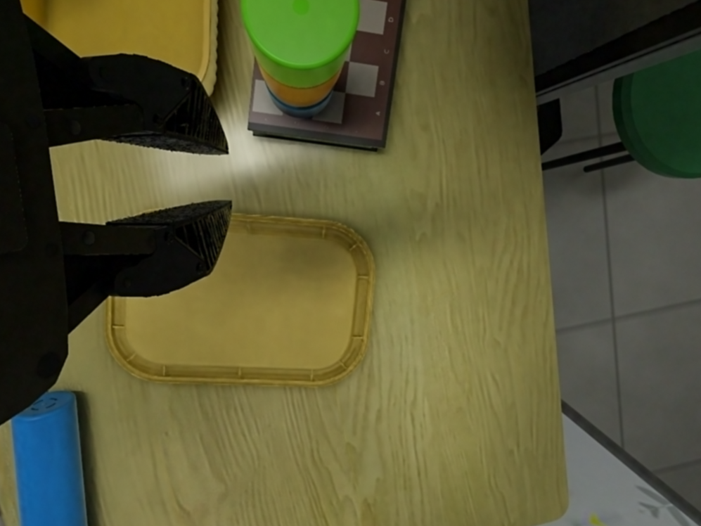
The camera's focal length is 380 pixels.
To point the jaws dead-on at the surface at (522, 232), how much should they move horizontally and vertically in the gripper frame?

Right 22.1 centimetres, down 6.0 centimetres

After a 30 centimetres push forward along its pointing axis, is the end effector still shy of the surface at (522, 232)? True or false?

False

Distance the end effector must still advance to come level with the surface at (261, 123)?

Roughly 12.3 centimetres

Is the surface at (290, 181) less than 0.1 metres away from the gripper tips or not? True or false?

False

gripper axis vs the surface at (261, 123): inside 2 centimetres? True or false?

False

